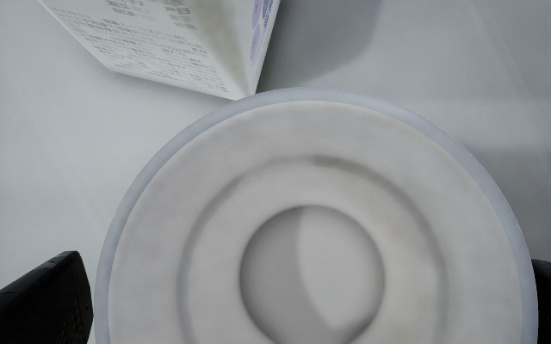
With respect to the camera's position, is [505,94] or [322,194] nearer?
[322,194]

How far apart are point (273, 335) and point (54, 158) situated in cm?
9.8

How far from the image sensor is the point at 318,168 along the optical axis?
121mm

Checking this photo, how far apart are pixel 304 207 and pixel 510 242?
0.09 metres

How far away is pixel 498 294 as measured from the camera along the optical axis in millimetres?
90

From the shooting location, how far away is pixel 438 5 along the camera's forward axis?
7.24 inches

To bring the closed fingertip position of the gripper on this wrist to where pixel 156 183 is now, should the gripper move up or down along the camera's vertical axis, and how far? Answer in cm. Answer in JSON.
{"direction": "up", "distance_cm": 2.6}

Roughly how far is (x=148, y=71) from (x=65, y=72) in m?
0.04

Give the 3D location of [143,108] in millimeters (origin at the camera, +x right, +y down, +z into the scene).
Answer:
(-47, -23, 185)

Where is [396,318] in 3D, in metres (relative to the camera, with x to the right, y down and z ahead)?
(0.032, 0.039, 0.139)

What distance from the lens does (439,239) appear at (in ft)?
0.37

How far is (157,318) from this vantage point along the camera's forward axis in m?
0.10

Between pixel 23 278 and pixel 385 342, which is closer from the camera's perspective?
pixel 23 278

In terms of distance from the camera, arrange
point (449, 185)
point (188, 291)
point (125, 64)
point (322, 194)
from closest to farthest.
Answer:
point (449, 185) < point (188, 291) < point (322, 194) < point (125, 64)

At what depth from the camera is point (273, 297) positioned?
0.534 ft

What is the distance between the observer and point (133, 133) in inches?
7.25

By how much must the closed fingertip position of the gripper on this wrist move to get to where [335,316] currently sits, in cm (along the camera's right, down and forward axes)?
(1.3, 1.6, 3.7)

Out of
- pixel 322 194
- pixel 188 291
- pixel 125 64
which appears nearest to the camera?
pixel 188 291

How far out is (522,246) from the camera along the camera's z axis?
85 millimetres

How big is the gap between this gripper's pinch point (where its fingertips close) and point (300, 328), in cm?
4.3

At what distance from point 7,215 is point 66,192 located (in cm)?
2.2

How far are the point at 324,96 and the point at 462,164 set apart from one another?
2.6 cm

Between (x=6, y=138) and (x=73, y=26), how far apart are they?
2.64 inches

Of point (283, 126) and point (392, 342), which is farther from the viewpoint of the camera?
point (392, 342)

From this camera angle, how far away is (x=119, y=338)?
0.09 m

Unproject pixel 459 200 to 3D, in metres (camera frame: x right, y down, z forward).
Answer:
(0.034, 0.005, 0.096)

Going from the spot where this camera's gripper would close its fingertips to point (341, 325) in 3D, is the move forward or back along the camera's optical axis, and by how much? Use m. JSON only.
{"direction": "forward", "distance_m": 0.037}
